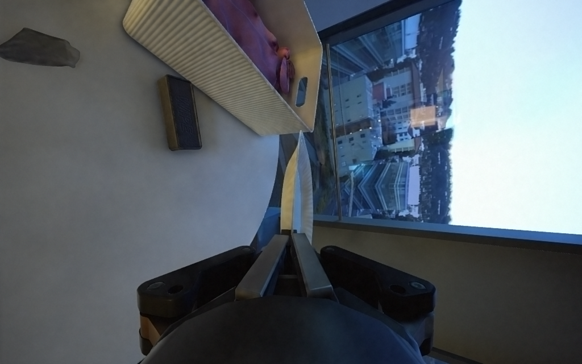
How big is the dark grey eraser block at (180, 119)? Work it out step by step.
True size: about 12.9 cm
Edges: (173, 75), (186, 150)
Size in pixels = sqrt((186 - 173)^2 + (150 - 75)^2) = 76 px
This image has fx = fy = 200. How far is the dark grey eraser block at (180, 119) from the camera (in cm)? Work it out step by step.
Depth = focal length * true size / size in pixels = 200 * 12.9 / 76 = 33.9 cm
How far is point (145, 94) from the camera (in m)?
0.327
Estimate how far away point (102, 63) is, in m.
0.281
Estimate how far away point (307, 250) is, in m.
0.101
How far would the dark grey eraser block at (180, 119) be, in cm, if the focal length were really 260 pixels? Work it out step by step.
Depth = focal length * true size / size in pixels = 260 * 12.9 / 76 = 44.1 cm
